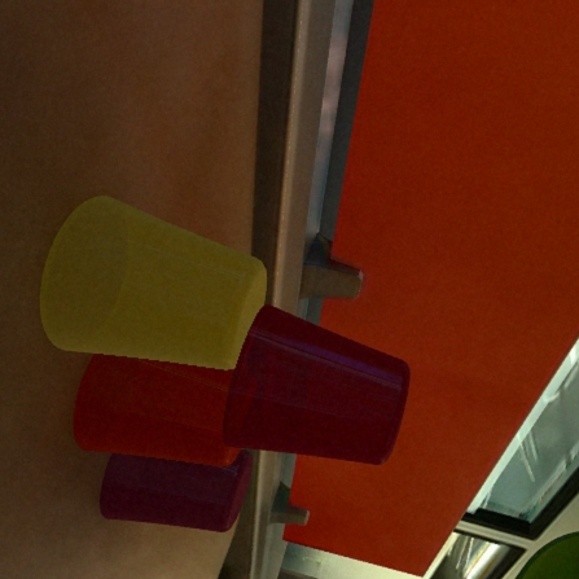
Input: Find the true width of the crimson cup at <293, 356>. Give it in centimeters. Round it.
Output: 8 centimeters
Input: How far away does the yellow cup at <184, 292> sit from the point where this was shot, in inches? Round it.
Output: 9 inches
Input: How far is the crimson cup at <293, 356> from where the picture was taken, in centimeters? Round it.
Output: 26 centimeters
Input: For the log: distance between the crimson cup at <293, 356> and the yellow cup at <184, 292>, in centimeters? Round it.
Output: 6 centimeters
